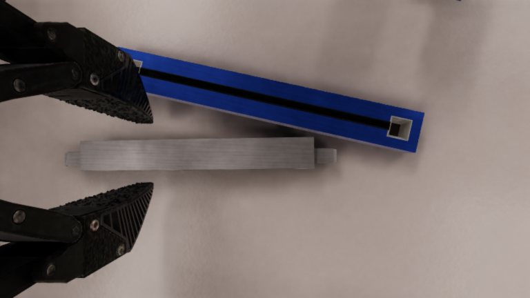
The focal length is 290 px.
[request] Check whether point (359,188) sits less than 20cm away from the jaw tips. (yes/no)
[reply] yes
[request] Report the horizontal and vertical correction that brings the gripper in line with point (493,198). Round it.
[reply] 23cm to the right and 3cm down
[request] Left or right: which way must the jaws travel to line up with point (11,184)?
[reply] left
